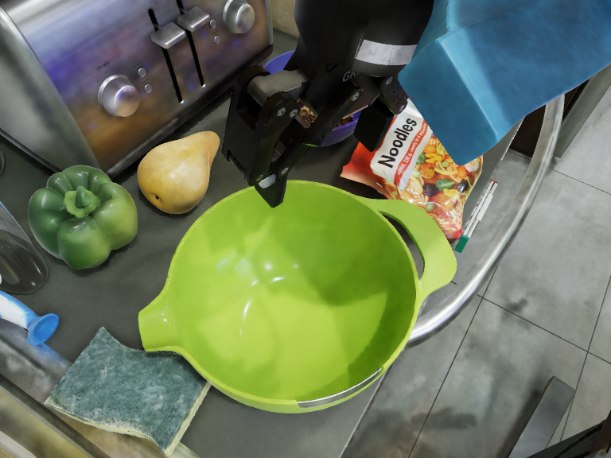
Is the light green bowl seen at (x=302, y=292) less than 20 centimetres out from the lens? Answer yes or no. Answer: No.
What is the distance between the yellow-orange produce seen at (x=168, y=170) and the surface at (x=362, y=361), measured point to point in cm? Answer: 24.7 centimetres.
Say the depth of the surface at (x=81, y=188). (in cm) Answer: 38.9 centimetres.
